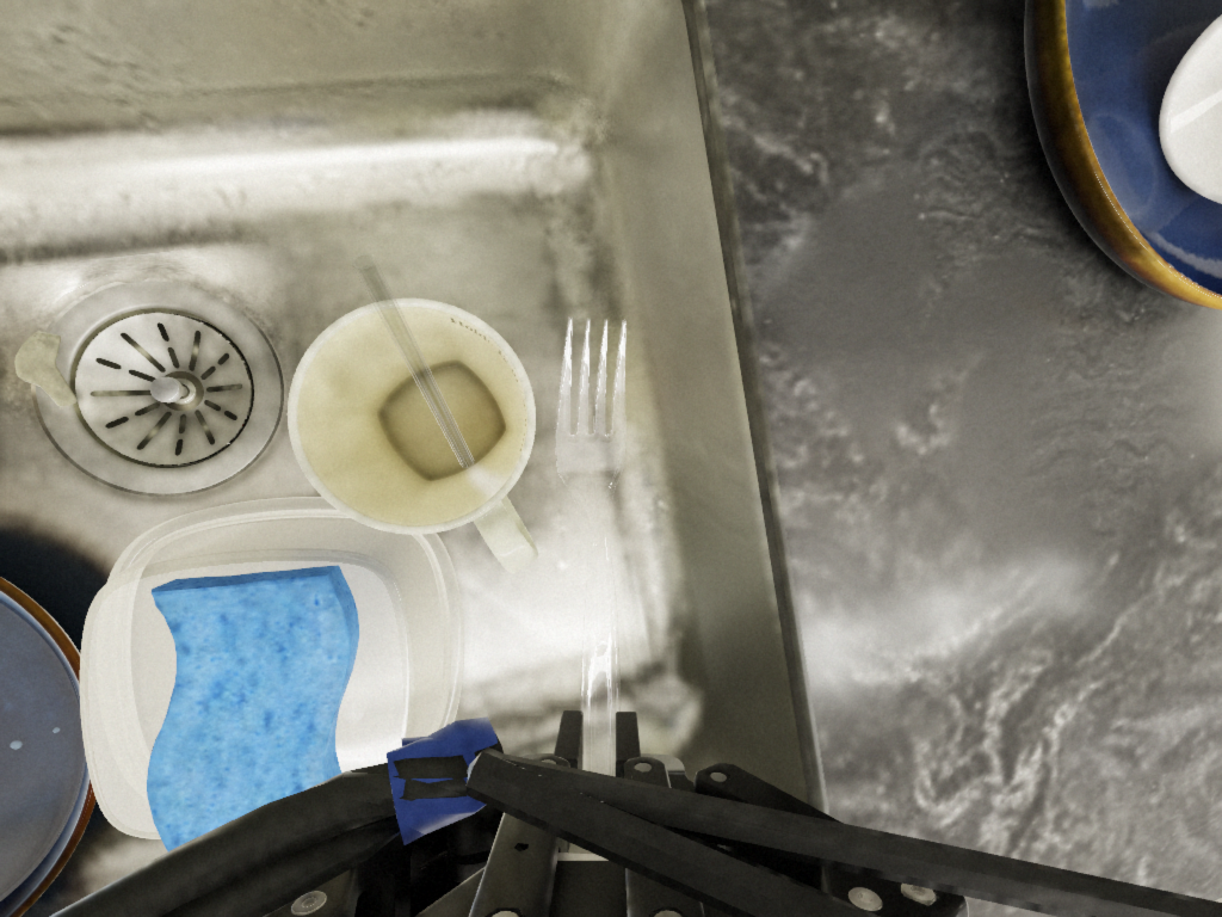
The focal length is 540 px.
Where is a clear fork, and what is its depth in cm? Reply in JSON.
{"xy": [585, 469], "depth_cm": 18.6}
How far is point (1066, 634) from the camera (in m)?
0.243
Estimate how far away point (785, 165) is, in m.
0.201
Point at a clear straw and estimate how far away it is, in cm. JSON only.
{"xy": [359, 262], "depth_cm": 18.4}
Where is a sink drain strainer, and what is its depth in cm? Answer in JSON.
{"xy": [186, 417], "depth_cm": 31.0}
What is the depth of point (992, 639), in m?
0.234
